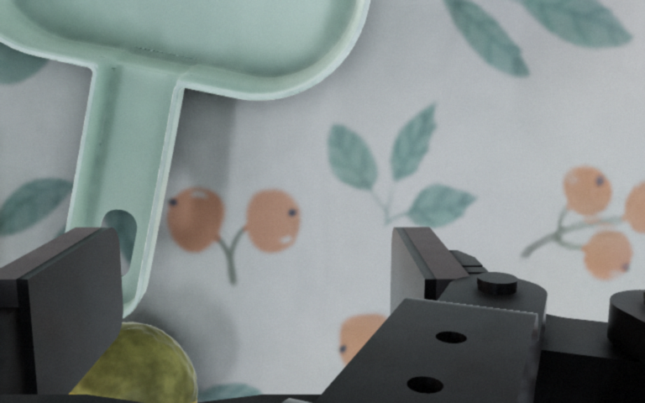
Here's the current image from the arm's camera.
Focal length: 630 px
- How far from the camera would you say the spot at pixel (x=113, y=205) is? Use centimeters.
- Roughly 20.4 cm
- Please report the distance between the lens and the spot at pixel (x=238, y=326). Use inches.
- Roughly 9.5 in
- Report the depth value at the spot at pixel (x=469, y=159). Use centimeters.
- Roughly 23.1 cm
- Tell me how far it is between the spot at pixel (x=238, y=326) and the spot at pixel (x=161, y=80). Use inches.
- Roughly 3.8 in
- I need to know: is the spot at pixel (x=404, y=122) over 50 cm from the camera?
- Nope
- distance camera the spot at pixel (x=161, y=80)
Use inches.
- Roughly 8.0 in
